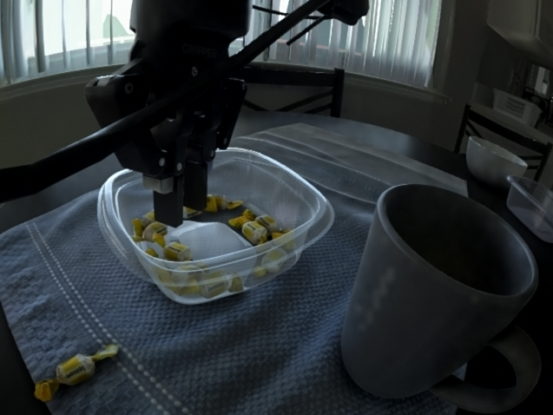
The sweet at x=75, y=365 is how far from the camera? Tell me briefly. Its depth is about 5 inches.
What's the camera depth reading for the white bowl at x=490, y=163? Tell me briefly. Estimated at 18 inches.
Which is further into the scene, the grey mug at x=457, y=287 or the empty clear plastic box at x=544, y=221? Tell me briefly. My answer is the empty clear plastic box.
Give me the range from the camera to the spot at pixel x=360, y=395. Tell me briefly. Close to 5 inches.
Give the depth of the spot at pixel x=159, y=41 relative to the camera. Tell me briefly. It's roughly 5 inches from the lens.
How far is the chair at x=524, y=141 from me, looking through this camera? Tell me briefly. 36 inches from the camera.
Which one is deeper in the image, the spot at pixel x=164, y=184 or the spot at pixel x=76, y=232? Tell me briefly. That's the spot at pixel x=76, y=232.
Let me check the distance from the spot at pixel x=512, y=355 to the grey mug at x=457, y=287. Tell me briefly. ~2 inches
